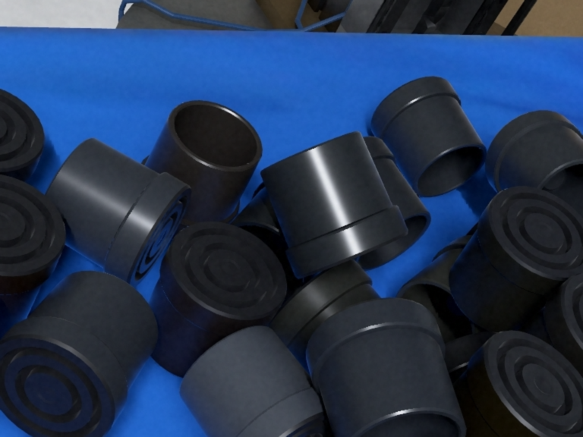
The distance separating the spot at pixel (x=304, y=243) and the dark grey cap @ (x=364, y=356) is roughly 0.047 m.
The estimated distance from the spot at pixel (x=559, y=123) to the spot at pixel (x=256, y=350) is 0.139 m.
Measured from the camera, the spot at pixel (x=414, y=138) is 0.388 m away.
From the look of it, the spot at pixel (x=484, y=347) is 0.266 m from the camera.
From the viewpoint of this photo, the dark grey cap @ (x=364, y=356) is 0.255 m away.
From the lens, the spot at pixel (x=304, y=243) is about 0.293 m away.
